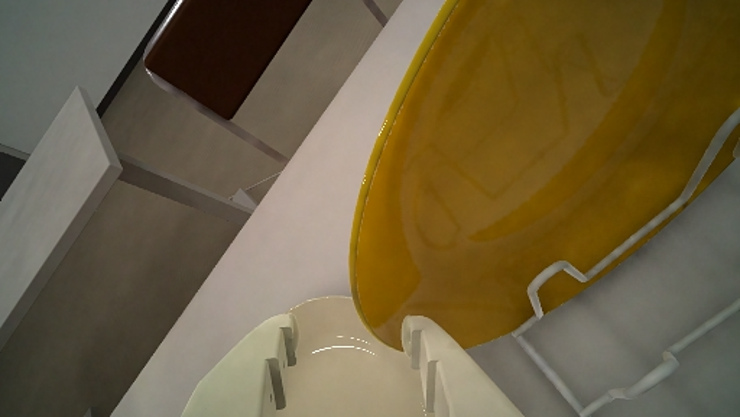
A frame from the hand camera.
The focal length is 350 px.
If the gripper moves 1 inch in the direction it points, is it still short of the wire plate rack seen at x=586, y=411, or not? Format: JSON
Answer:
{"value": true}
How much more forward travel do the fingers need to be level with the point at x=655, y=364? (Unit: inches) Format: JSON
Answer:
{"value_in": 2.6}
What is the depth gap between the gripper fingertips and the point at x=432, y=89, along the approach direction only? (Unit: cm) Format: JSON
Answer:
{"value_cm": 3.3}
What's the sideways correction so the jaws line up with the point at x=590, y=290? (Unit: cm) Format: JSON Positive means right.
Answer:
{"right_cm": 13.7}
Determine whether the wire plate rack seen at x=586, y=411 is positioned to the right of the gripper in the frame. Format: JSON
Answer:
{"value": true}
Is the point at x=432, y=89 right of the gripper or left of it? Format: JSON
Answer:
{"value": "right"}
